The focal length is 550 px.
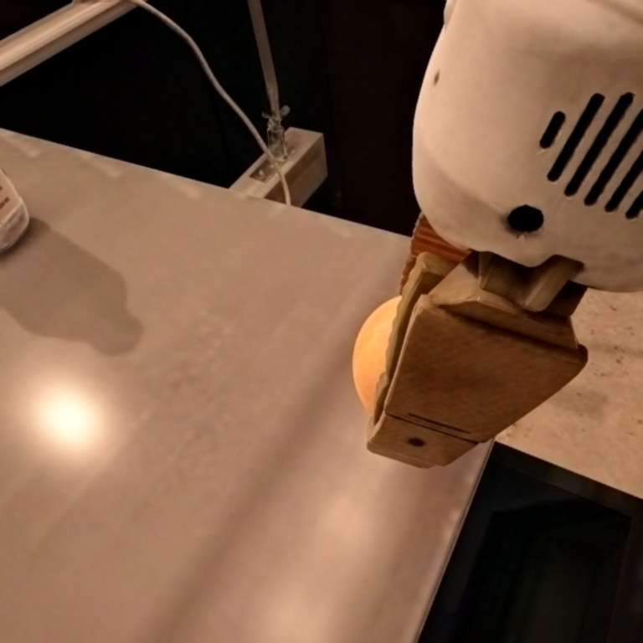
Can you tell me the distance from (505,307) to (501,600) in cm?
42.3

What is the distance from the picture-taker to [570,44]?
0.089m

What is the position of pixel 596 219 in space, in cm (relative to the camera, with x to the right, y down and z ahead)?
(5.3, -1.9, 10.5)

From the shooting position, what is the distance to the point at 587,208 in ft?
0.340

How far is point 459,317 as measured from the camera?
13.9cm

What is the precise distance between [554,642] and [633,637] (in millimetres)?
102

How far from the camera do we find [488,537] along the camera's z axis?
0.496 metres

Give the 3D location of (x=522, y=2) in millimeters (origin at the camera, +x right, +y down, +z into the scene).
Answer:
(34, -54, 92)

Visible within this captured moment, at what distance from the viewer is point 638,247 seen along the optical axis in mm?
106

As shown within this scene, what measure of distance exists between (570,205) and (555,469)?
380mm

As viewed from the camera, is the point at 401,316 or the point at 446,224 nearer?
the point at 446,224

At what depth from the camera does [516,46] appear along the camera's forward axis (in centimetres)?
9.4

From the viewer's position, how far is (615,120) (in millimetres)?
95

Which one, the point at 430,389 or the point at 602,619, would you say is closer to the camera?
the point at 430,389

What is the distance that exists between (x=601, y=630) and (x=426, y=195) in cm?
38.3

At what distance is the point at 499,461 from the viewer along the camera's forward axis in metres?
0.439

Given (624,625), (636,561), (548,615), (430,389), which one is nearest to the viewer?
(430,389)

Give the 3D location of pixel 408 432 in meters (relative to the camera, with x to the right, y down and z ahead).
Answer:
(0.029, 0.037, 0.181)

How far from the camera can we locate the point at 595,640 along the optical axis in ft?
1.251

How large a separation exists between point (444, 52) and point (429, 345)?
7.0 centimetres

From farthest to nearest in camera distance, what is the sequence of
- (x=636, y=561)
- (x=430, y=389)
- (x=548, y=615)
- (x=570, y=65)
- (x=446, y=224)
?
(x=548, y=615), (x=636, y=561), (x=430, y=389), (x=446, y=224), (x=570, y=65)

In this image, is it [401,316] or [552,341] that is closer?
[552,341]

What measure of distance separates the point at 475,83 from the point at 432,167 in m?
0.021
